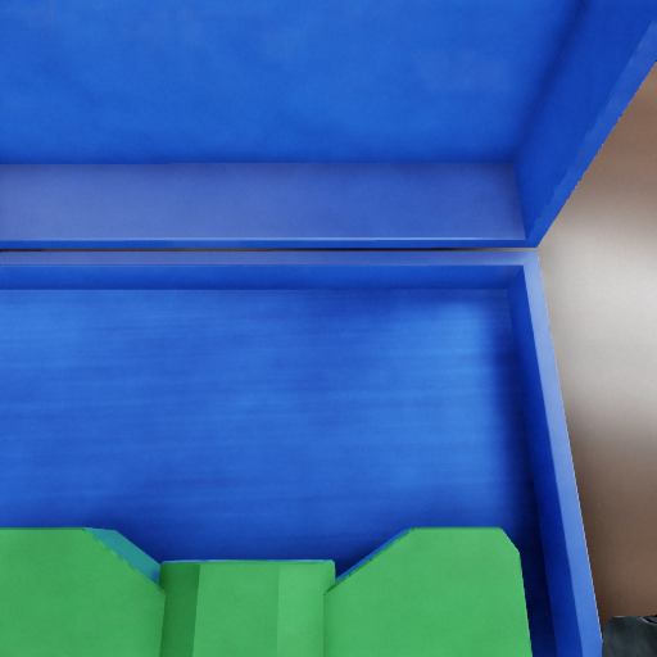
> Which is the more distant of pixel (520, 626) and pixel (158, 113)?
Pixel (158, 113)
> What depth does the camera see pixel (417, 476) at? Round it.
9 centimetres
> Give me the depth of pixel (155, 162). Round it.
10 centimetres
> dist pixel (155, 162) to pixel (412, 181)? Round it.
5 centimetres
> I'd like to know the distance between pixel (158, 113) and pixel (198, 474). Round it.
6 centimetres
